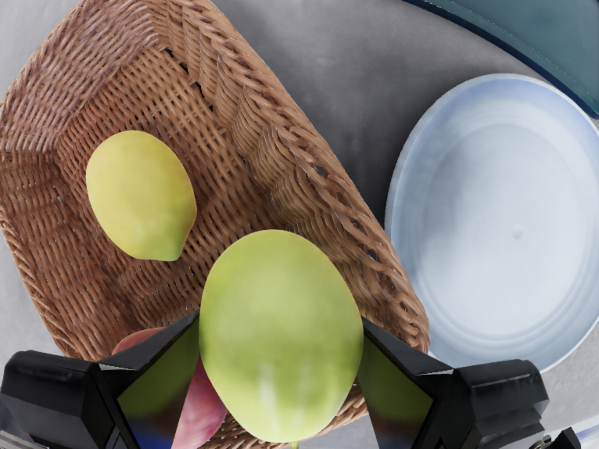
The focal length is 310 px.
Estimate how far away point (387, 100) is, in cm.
15.9
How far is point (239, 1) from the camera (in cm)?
15.4
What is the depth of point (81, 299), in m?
0.174
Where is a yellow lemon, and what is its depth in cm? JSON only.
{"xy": [155, 198], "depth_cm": 12.7}
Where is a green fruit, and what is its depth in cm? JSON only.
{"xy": [252, 327], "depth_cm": 9.2}
